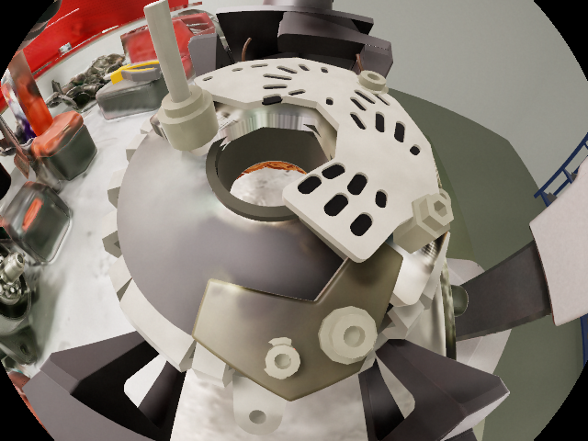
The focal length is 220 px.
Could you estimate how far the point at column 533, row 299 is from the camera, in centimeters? 18 cm from the camera.
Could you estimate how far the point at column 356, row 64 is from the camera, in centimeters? 12 cm from the camera.
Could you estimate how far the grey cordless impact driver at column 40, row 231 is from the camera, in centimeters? 11 cm from the camera.
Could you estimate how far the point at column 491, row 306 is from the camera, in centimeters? 27 cm from the camera.
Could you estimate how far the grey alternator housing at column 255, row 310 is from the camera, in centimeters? 4 cm from the camera.
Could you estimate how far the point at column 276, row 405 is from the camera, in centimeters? 5 cm from the camera.
